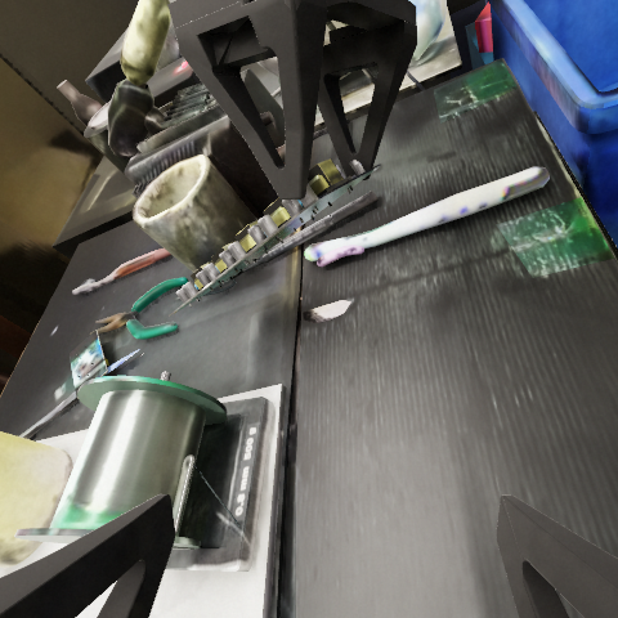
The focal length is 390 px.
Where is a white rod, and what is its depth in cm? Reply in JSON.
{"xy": [420, 220], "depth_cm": 32.3}
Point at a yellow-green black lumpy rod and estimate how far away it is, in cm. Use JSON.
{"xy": [137, 63], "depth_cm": 35.9}
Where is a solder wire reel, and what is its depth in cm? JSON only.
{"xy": [231, 448], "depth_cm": 27.3}
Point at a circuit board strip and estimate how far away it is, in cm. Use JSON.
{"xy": [331, 177], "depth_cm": 20.4}
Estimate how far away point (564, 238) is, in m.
0.274
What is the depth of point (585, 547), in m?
0.073
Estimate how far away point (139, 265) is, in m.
0.488
